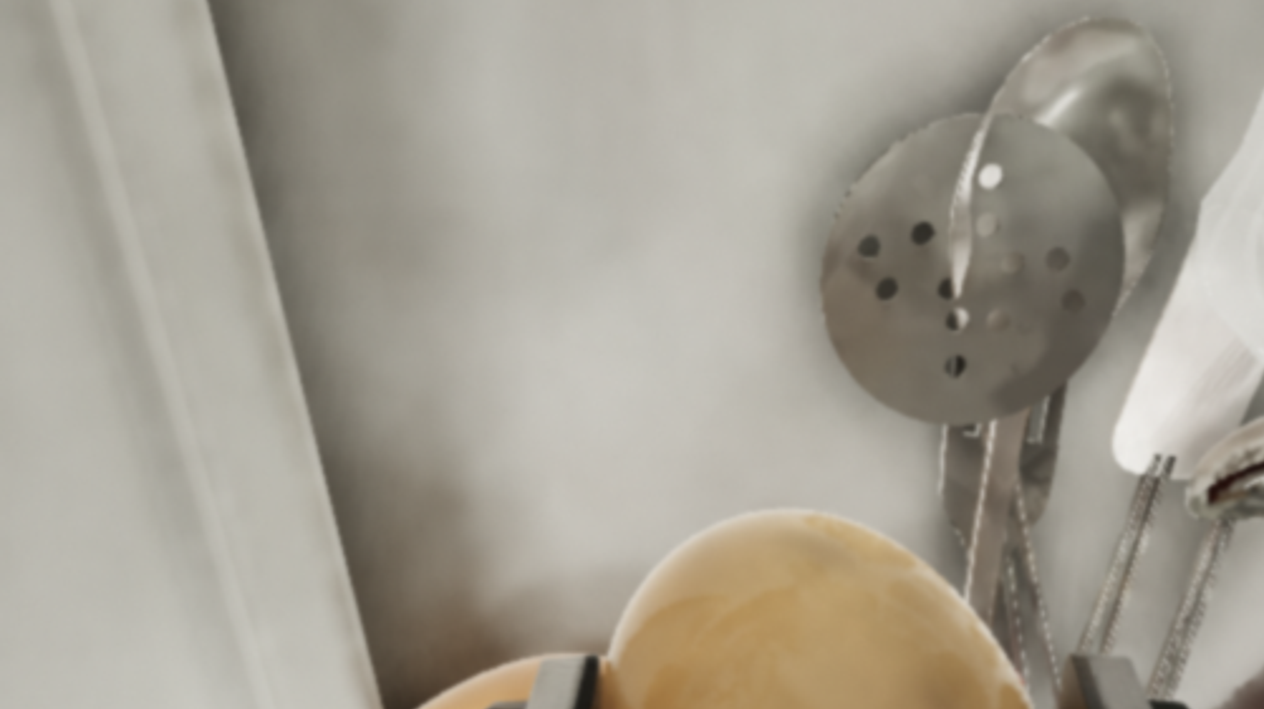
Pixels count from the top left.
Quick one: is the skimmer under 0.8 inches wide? nope
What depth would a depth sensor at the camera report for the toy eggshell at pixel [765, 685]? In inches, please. 5.6
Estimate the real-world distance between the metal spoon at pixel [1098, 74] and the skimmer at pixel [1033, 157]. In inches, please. 0.6
